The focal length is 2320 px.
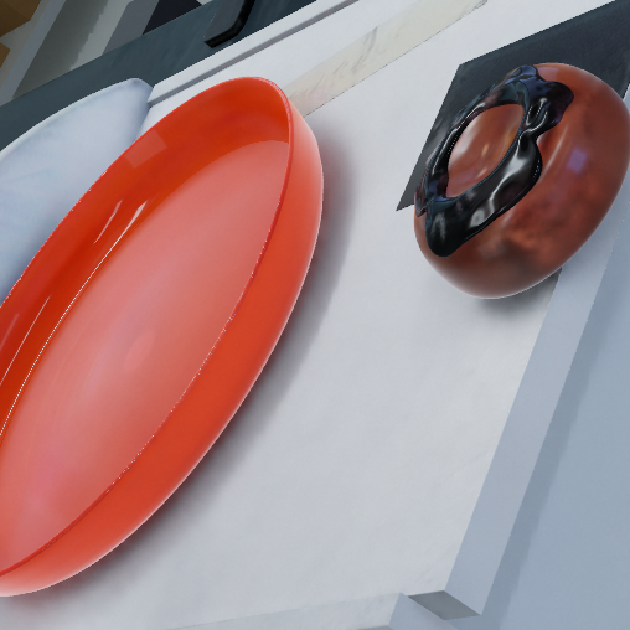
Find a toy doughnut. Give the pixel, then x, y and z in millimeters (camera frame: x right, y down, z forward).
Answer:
(521, 228), at (48, -20, 539)

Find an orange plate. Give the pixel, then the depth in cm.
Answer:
(50, 455), 73.1 cm

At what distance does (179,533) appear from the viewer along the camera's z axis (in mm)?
635

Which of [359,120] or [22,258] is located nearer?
[359,120]

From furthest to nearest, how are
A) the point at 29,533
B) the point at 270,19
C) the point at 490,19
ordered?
the point at 270,19 → the point at 29,533 → the point at 490,19

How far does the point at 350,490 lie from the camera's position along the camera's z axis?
1.878 feet

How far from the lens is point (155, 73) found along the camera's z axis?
1.240 meters

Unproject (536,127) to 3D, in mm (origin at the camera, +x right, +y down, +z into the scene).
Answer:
(52, -44, 542)

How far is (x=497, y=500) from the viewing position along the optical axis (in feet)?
1.730

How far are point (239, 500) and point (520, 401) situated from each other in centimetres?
10.9

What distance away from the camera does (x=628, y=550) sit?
22.40 inches

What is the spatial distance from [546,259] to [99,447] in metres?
0.207

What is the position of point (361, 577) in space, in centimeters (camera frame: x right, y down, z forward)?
(1.1, 6.2, 54.5)

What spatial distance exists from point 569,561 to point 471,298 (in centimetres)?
7.0

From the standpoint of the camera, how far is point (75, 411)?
735 millimetres

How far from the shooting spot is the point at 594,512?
1.854ft

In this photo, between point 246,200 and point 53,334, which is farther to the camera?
point 53,334

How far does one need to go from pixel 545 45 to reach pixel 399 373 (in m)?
0.104

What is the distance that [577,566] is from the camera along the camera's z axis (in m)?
0.558
